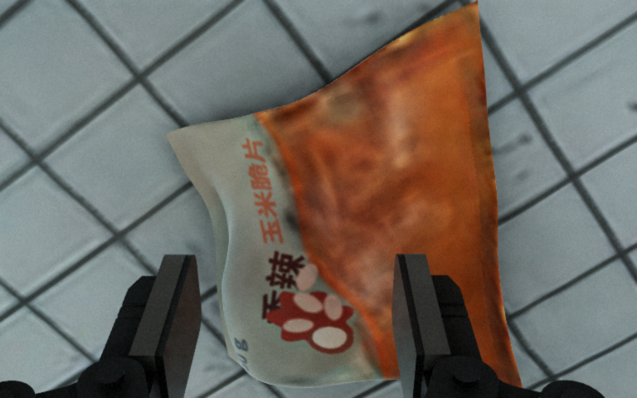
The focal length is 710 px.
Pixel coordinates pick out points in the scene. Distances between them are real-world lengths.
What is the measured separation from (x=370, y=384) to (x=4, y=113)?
0.551 feet

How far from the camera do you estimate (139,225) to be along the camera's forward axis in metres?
0.247

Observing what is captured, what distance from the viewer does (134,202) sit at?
24.2cm

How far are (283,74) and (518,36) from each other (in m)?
0.073

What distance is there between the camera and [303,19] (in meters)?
0.212

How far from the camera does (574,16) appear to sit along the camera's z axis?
21.2 centimetres

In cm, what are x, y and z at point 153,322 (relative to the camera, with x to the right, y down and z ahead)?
(-3.4, 2.5, 14.4)

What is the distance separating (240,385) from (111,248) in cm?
7.8

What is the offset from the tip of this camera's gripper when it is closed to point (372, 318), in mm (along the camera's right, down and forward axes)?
(22, 14, 48)

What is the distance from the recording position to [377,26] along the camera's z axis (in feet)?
0.698

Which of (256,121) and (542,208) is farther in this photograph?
(542,208)

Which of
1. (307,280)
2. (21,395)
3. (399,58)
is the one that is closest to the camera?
(21,395)

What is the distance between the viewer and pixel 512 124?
0.230 meters

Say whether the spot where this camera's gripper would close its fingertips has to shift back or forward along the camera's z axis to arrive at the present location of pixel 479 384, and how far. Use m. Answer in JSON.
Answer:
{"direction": "back", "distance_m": 0.042}

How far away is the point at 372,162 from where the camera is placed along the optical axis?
20.0 cm

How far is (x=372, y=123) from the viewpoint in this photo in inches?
7.72

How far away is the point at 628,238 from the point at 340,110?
12.3 centimetres

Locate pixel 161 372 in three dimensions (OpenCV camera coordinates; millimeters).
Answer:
(-31, 34, 137)

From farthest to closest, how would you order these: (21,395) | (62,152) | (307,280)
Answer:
(62,152)
(307,280)
(21,395)

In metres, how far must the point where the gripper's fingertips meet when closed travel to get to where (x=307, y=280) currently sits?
0.040

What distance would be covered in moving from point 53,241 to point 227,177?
0.077 meters

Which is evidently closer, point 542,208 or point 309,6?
point 309,6

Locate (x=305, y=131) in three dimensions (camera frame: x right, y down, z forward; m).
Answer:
(-0.004, -0.019, 0.200)

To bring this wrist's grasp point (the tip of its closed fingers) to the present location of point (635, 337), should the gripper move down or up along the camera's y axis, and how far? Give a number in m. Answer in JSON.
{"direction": "down", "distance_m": 0.030}

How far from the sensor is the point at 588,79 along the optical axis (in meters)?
0.222

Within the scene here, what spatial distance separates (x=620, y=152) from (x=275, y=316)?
0.126 m

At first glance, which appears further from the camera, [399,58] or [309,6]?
[309,6]
